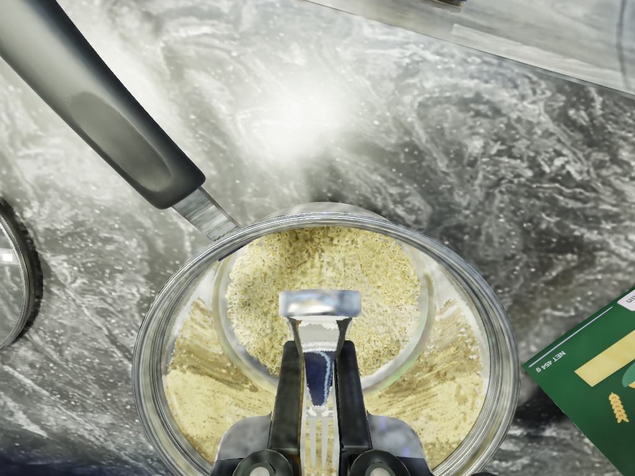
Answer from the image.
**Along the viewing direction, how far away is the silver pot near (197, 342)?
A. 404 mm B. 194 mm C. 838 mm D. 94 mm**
B. 194 mm

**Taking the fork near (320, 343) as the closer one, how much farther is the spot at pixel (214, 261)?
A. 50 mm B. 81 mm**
A. 50 mm

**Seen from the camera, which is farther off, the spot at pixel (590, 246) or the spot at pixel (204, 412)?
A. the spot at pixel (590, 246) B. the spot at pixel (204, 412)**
A. the spot at pixel (590, 246)

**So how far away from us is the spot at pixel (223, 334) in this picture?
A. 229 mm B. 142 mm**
A. 229 mm

